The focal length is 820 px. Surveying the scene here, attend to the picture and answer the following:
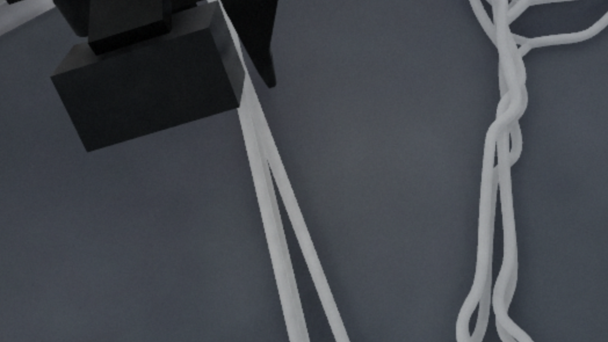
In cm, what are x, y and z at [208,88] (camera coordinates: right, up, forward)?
(-2.4, 2.1, 20.6)

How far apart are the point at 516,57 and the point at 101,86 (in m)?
0.216

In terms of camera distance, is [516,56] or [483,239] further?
[516,56]

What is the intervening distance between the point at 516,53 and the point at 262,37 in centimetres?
12.7

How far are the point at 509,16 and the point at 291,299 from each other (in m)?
0.158

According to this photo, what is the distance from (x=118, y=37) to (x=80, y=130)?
26mm

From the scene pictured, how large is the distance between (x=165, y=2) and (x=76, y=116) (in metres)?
0.037

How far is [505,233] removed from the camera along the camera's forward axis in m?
0.343

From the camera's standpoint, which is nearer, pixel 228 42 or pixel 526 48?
pixel 228 42

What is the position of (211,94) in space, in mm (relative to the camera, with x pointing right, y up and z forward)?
(-23, 19, 207)

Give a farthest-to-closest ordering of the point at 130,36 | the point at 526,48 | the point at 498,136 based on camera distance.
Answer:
the point at 526,48 → the point at 498,136 → the point at 130,36

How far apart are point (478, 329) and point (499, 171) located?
0.222 feet

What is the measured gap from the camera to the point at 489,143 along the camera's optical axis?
13.66 inches

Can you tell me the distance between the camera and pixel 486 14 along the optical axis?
38.4 cm

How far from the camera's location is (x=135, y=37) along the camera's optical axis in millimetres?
205

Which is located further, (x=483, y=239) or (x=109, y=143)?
(x=483, y=239)

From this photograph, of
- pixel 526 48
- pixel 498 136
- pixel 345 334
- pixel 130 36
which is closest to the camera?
pixel 130 36

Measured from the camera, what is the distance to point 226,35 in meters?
0.218

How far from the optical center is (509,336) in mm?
339

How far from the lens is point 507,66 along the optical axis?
0.357 metres

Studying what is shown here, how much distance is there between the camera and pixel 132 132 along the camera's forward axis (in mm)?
211

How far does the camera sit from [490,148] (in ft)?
1.135

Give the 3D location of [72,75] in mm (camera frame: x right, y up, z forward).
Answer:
(-57, 24, 204)
